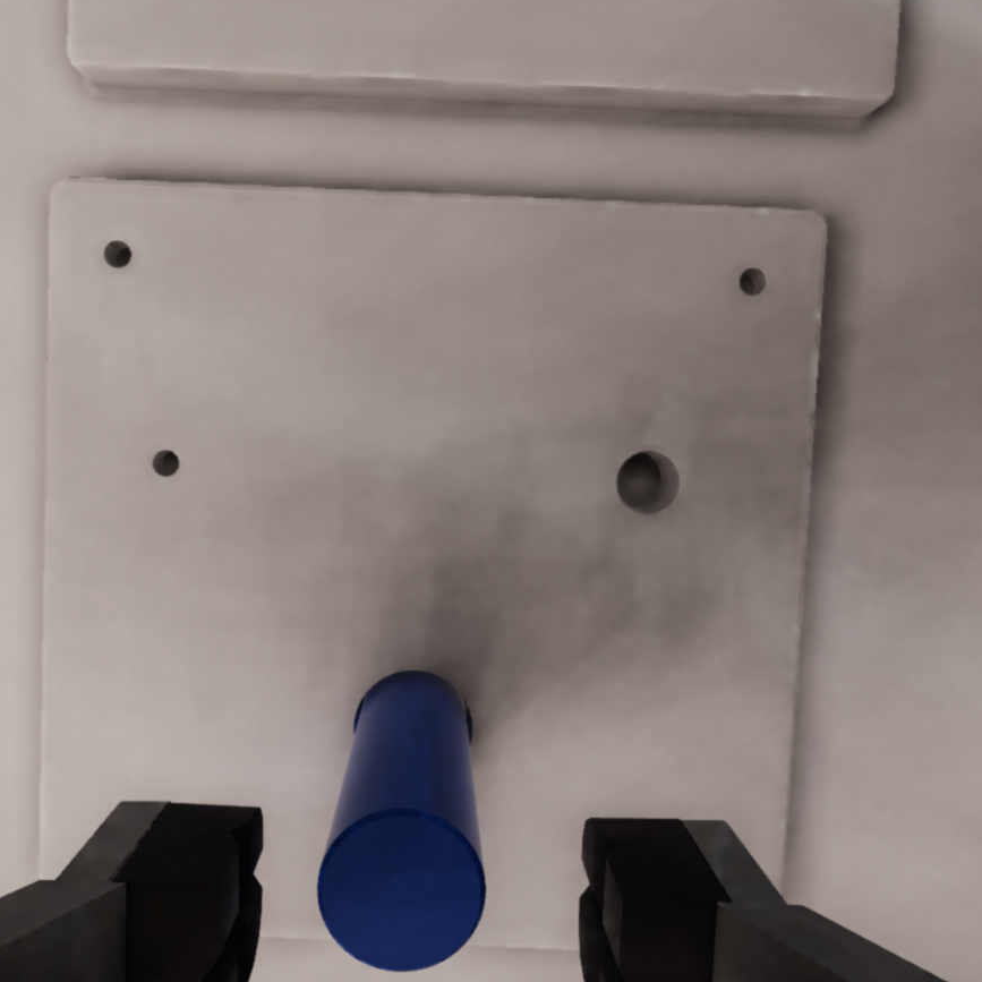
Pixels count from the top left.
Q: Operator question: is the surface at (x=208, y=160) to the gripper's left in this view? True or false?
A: True
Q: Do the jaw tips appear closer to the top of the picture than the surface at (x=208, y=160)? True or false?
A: False
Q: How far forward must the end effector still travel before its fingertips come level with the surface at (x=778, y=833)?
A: 3 centimetres
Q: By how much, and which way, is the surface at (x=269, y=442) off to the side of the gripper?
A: 2 centimetres to the left
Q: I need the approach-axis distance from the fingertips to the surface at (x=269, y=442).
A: 3 centimetres
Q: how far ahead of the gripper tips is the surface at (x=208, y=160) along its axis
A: 4 centimetres
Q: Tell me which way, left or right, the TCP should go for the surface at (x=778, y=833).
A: Right
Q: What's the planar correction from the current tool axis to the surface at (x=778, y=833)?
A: 5 centimetres to the right, 1 centimetre down
